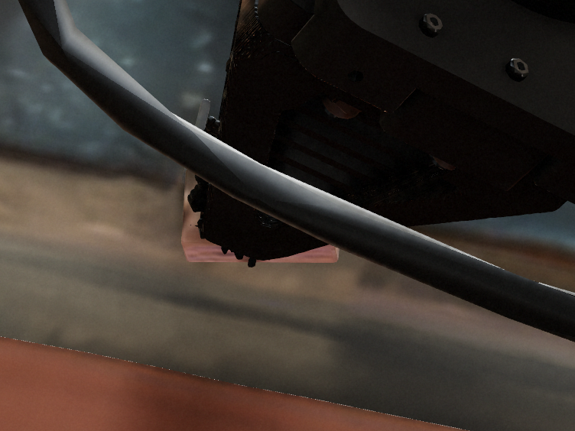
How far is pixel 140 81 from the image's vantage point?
1.601 feet

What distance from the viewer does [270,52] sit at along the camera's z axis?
322mm

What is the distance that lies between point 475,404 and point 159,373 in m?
0.074

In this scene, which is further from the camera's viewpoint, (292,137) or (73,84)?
(73,84)

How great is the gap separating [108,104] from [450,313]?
19.5 cm

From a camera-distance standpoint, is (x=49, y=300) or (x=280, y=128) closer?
(x=280, y=128)

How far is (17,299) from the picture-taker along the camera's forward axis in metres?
0.442

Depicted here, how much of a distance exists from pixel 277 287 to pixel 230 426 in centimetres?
6.4

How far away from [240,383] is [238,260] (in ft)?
0.133

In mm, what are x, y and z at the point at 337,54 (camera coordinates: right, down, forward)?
(8, -24, 296)

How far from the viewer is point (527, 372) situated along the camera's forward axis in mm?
436

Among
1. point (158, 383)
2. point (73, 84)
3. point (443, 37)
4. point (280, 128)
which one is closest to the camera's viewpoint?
point (443, 37)

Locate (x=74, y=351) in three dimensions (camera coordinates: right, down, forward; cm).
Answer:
(-4.3, 2.8, 40.2)

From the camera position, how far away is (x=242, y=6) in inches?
12.93

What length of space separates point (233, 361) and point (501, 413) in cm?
6.0

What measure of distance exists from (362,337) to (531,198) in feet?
0.342

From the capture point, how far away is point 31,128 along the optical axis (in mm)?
476

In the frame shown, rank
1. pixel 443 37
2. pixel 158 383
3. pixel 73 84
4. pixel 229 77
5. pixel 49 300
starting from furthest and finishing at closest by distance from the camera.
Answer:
pixel 73 84 → pixel 49 300 → pixel 158 383 → pixel 229 77 → pixel 443 37

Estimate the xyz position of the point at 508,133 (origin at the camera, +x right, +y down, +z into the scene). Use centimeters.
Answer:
(3.4, -1.3, 30.5)

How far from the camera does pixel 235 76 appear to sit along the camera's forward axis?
13.06 inches

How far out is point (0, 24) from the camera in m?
0.498

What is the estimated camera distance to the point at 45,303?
44.2 cm
